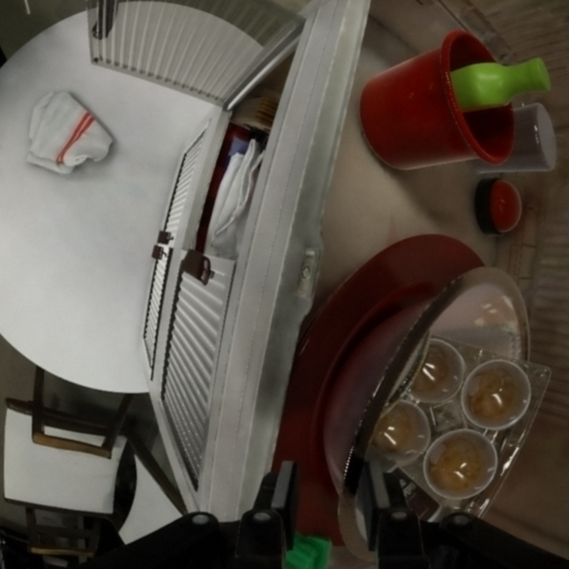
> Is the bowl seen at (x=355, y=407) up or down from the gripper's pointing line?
up
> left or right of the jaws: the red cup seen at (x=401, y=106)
right
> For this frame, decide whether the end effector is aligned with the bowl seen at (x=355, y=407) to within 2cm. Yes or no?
no
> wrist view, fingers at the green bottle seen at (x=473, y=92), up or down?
up
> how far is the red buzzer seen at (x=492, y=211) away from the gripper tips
~28.8cm
